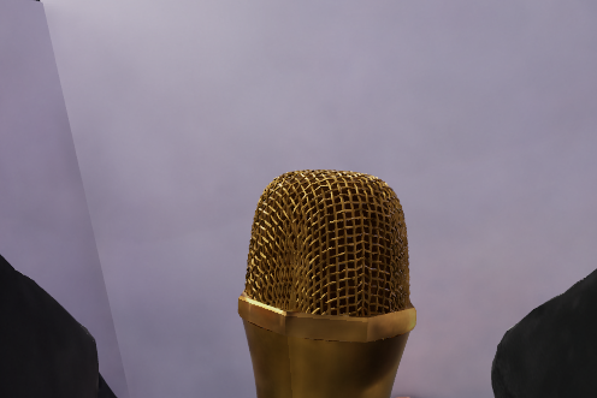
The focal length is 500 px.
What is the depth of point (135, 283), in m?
0.883
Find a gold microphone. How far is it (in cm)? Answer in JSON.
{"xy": [355, 337], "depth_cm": 12.0}
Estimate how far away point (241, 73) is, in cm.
76.3
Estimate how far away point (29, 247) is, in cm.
81.2
